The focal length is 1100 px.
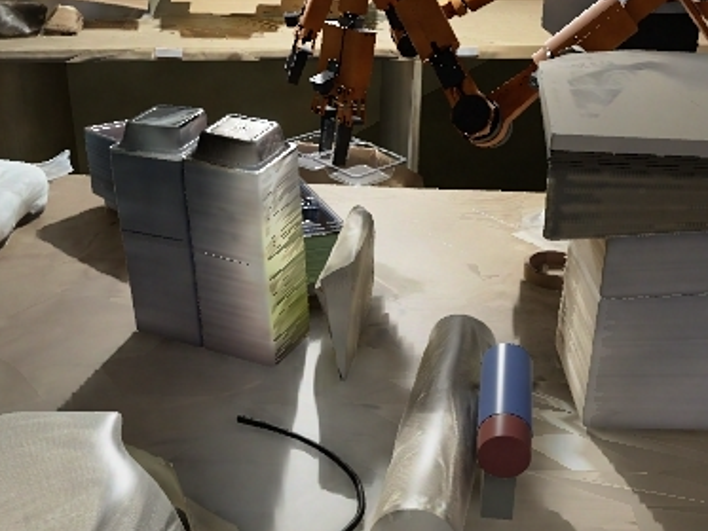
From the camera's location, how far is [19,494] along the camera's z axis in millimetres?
934

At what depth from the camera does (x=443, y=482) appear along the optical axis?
3.330ft

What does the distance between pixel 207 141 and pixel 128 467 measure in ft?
1.43

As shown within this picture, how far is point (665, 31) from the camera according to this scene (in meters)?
1.77

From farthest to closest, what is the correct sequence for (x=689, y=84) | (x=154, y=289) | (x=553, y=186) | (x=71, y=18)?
1. (x=71, y=18)
2. (x=154, y=289)
3. (x=689, y=84)
4. (x=553, y=186)

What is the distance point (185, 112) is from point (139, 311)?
10.50 inches

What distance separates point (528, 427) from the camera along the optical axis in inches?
41.70

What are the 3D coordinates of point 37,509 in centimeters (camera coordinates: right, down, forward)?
(-26.3, 20.2, 91.7)

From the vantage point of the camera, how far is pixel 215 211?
1289 millimetres

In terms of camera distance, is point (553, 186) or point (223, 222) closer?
point (553, 186)

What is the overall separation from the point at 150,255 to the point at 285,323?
0.612 ft

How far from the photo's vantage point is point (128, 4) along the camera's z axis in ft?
8.44

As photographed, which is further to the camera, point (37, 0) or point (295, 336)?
point (37, 0)

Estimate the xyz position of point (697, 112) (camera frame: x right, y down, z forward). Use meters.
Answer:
(0.359, -0.160, 1.134)

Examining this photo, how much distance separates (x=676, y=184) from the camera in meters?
1.09

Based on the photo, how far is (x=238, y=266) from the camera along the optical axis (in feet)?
4.30

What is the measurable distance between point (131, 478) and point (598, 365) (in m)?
0.53

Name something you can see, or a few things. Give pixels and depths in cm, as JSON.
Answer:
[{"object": "roll", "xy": [433, 526], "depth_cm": 97.7}, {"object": "blue cylinder", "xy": [503, 427], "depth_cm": 104.1}]
